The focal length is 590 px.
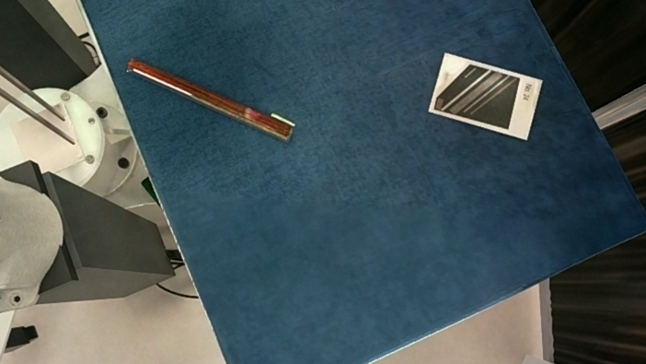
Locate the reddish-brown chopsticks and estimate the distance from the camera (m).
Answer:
(209, 99), 0.808 m

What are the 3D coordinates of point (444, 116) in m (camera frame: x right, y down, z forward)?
(0.166, -0.090, 0.835)

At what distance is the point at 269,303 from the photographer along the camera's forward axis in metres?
0.775

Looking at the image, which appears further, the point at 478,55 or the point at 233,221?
the point at 478,55

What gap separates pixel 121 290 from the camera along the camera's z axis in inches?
50.11

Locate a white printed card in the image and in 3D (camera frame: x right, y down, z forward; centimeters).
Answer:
[478, 106], at (21.5, -10.4, 83.8)

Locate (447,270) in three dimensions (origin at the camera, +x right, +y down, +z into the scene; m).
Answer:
(0.163, 0.116, 0.799)

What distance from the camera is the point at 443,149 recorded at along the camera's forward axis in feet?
2.713

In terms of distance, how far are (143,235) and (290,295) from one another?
590mm

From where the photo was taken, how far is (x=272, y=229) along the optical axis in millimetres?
792

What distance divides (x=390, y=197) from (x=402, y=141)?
8.0cm

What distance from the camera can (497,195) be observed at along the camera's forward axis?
2.693 feet

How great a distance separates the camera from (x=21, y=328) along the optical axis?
1.358 meters

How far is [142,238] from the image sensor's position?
4.053ft

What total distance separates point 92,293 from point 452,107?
0.736 meters

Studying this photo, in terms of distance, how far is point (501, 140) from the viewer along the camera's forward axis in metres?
0.835

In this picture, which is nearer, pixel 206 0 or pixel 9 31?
pixel 206 0

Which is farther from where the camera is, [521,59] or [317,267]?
[521,59]

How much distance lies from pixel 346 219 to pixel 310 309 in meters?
0.127
